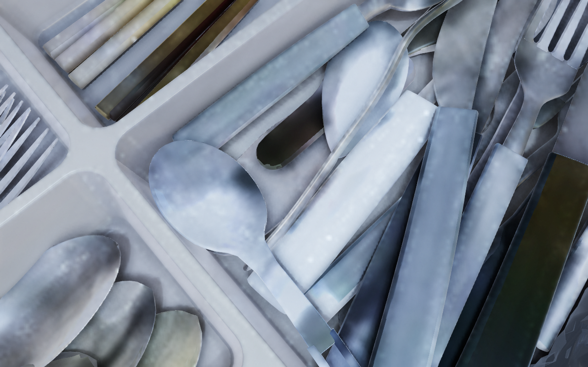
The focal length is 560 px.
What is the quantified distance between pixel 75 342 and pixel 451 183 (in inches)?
5.87

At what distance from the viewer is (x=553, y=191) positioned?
0.639 feet

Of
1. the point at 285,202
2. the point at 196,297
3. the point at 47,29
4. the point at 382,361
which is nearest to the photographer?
the point at 382,361

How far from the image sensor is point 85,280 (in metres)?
0.206

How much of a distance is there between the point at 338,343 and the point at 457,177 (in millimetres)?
70

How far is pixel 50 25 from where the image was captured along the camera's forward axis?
0.251 m

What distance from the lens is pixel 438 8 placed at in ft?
0.717

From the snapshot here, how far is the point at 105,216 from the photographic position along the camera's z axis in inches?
8.56

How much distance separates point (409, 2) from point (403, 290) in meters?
0.122

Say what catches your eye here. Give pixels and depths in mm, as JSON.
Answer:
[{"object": "grey knife", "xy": [424, 297], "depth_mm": 178}, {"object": "fork", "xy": [27, 179], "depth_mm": 218}, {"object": "white utensil", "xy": [336, 206], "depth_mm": 204}, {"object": "chopstick", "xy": [90, 68], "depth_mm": 238}, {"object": "spoon", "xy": [346, 23], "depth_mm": 223}]

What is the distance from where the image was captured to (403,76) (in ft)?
0.735

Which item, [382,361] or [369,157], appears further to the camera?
[369,157]

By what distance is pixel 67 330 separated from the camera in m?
0.199

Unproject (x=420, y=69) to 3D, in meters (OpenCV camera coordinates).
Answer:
(0.056, -0.051, 0.247)

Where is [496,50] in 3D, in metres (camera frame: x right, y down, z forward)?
(0.081, -0.053, 0.223)

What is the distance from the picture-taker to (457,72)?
21.7 centimetres

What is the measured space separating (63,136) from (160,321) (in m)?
0.081

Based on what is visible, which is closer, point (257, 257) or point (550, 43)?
point (257, 257)
